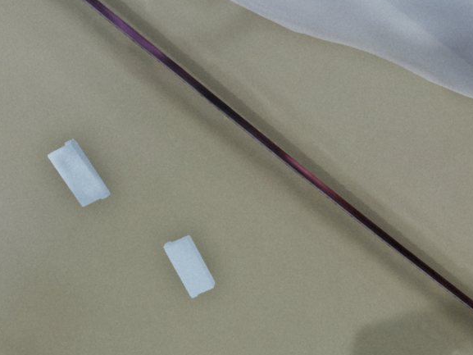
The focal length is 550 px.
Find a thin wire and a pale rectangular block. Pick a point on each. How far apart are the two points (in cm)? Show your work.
Thin wire: pixel (406, 252), depth ≈ 12.5 cm
Pale rectangular block: pixel (84, 184), depth ≈ 12.0 cm
Gap across the image ≈ 7.3 cm
Depth gap = 12.5 − 12.0 = 0.5 cm
Distance = √(gap across the image² + depth gap²) = √(7.3² + 0.5²) = 7.3 cm
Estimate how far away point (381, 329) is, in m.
0.14
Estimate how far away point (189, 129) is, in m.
0.12
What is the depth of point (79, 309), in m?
0.13
